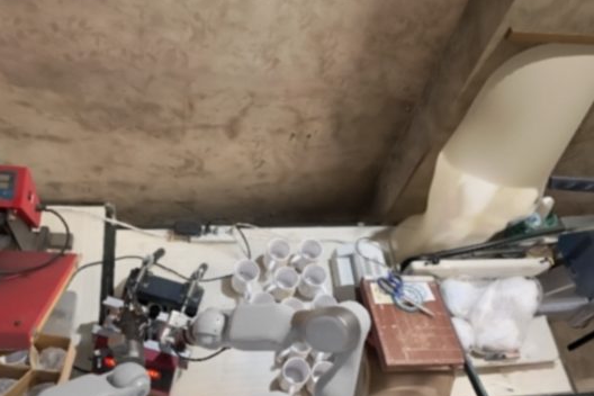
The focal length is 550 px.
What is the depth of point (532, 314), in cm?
189.5
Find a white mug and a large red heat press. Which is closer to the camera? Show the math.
White mug: at (294, 380), depth ≈ 174.0 cm
Large red heat press: at (8, 297), depth ≈ 125.2 cm
Compare the depths: 125.2 < 174.0
Closer: large red heat press
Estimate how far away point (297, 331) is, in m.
1.173
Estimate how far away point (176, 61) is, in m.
1.487
